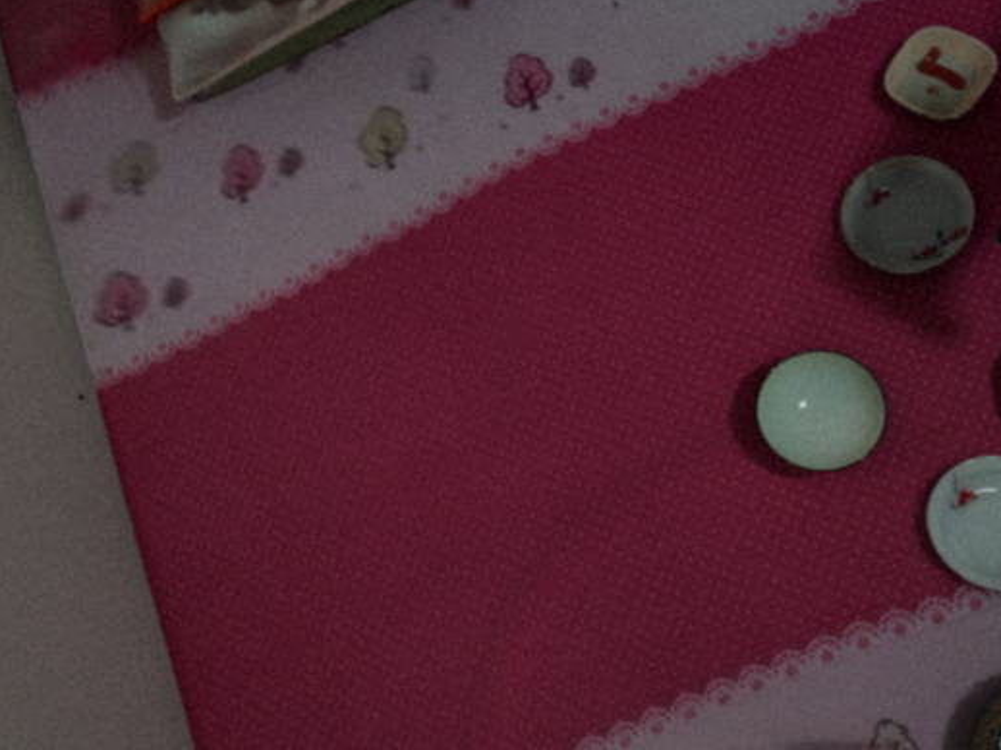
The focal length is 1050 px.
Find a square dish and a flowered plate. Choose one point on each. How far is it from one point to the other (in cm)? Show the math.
Square dish: at (947, 55), depth ≈ 120.5 cm
Flowered plate: at (886, 223), depth ≈ 119.0 cm
Gap in the image plane ≈ 21.0 cm
Depth gap = 120.5 - 119.0 = 1.5 cm
Total distance = √(gap in the image plane² + depth gap²) = √(21.0² + 1.5²) = 21.1 cm
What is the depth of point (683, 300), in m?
1.246
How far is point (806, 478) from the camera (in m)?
1.157
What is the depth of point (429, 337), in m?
1.336
